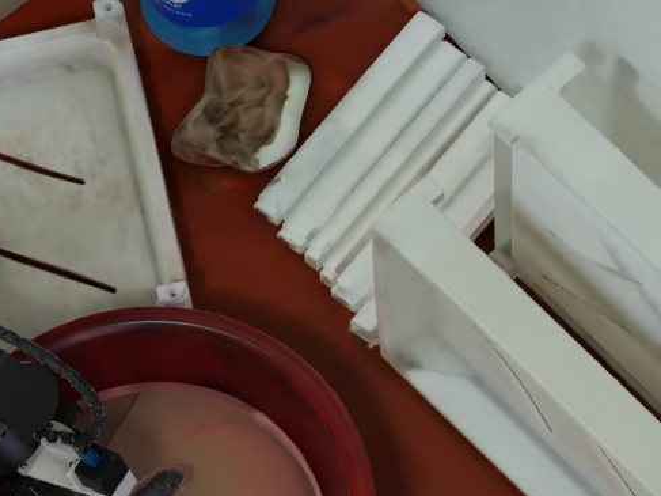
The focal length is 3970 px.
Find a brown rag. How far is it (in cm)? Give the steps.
Pixel: (246, 137)
Edges: (228, 165), (255, 47)
Size in the image = √((255 - 228)² + (165 - 47)²) = 121 px
Actual size ≈ 10.6 cm
Distance = focal length · actual size / size in the image = 3970 · 10.6 / 121 = 347.8 cm
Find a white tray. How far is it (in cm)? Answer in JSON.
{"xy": [540, 423], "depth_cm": 330.7}
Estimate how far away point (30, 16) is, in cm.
352.5
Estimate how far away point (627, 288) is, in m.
3.178
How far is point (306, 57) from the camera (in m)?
3.489
